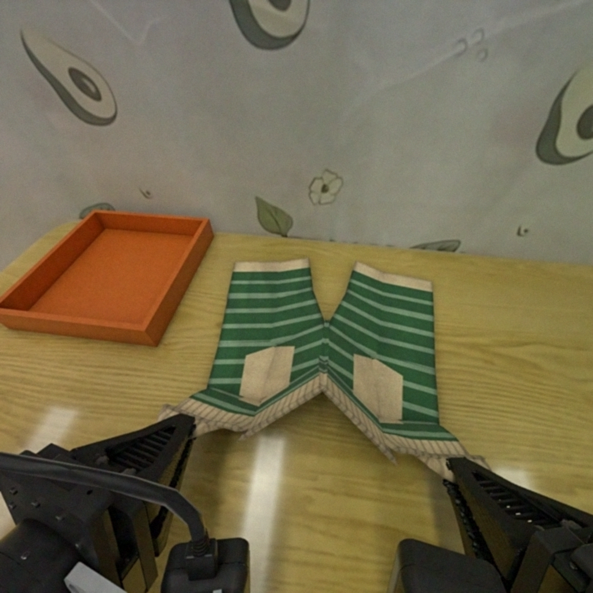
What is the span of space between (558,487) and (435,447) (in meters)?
0.14

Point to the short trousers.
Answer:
(379, 307)

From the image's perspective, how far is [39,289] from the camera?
40.6cm

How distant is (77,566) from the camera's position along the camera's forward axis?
0.12m

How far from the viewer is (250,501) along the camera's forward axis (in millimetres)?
256

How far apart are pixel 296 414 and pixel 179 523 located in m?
0.14

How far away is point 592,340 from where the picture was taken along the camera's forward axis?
0.36m

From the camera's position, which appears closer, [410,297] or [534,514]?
[534,514]

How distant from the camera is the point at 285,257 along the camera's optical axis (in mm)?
468

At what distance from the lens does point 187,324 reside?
382mm

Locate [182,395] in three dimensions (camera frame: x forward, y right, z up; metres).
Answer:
(0.320, -0.131, -0.113)

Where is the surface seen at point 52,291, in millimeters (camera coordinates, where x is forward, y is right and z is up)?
(417, -364, 7)

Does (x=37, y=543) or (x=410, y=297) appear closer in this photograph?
(x=37, y=543)

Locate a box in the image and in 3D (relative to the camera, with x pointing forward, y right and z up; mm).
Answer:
(139, 261), at (458, -257, 58)

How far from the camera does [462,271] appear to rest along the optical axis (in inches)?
17.55

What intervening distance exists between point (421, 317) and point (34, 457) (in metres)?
0.39

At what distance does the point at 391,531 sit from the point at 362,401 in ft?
0.35

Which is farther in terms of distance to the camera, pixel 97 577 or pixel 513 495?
pixel 513 495

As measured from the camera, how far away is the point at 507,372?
1.100 feet
